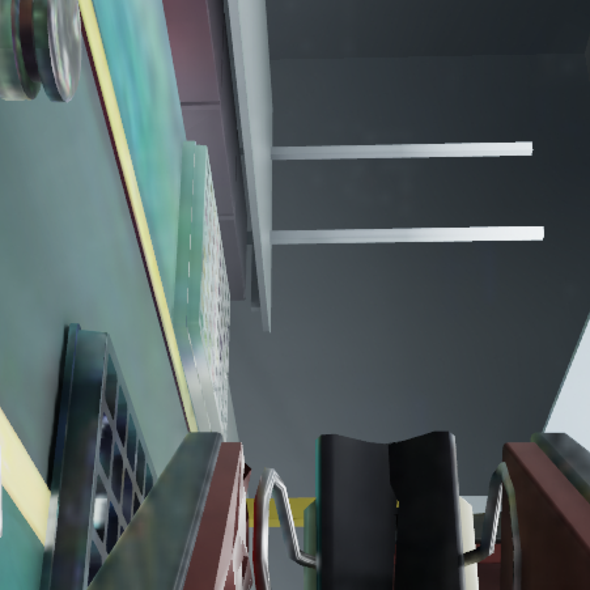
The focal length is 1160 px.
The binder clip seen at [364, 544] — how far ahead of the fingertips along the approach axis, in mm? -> Approx. 18 millimetres
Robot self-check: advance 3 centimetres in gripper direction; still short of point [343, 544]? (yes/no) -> No
